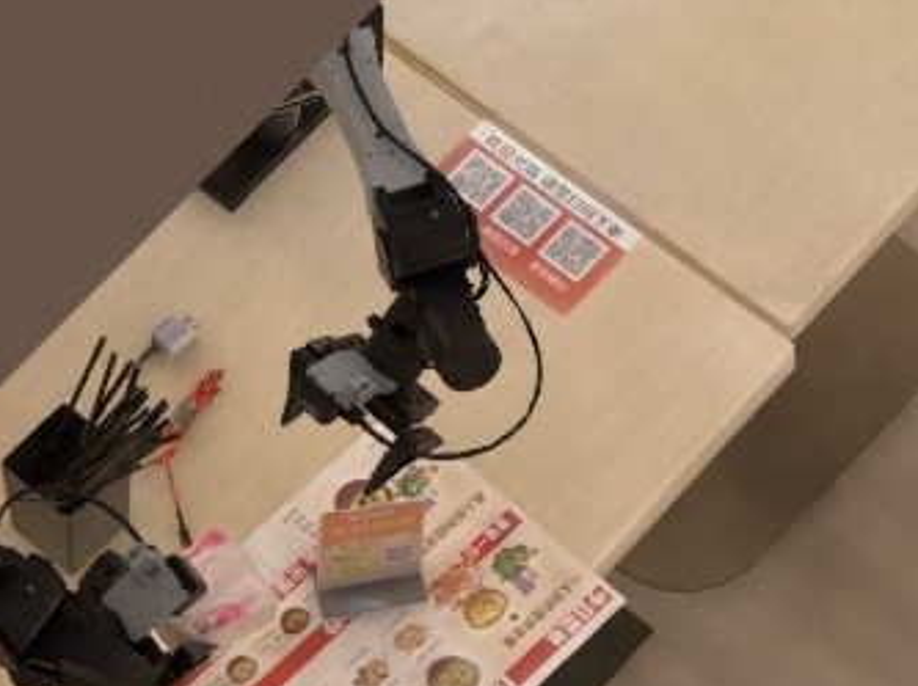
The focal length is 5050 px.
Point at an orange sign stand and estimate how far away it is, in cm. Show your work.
Location: (384, 552)
Edges: (312, 568), (421, 550)
Apparent size = sqrt((421 - 312)^2 + (568 - 550)^2) = 110 px
True size: about 10.3 cm
Distance = focal length * true size / apparent size = 5050 * 10.3 / 110 = 472.9 cm
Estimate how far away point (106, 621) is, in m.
4.358
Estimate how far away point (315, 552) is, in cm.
471.3
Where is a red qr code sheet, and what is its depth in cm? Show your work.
Location: (500, 180)
Edges: (443, 157), (603, 276)
Apparent size = sqrt((603 - 443)^2 + (276 - 157)^2) = 199 px
True size: about 20.1 cm
Distance = focal length * true size / apparent size = 5050 * 20.1 / 199 = 510.1 cm
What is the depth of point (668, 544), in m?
5.551
